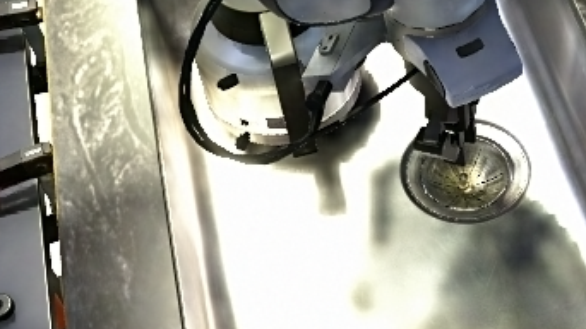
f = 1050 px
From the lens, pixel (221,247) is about 1.010 meters away.
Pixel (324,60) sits 0.875 meters from the camera.
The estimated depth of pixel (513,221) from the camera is 0.990 meters.
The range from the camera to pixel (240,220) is 1.028 meters.
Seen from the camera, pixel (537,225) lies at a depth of 0.984 meters.
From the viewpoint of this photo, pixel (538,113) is 1.055 meters away.
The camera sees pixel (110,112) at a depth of 0.935 meters.
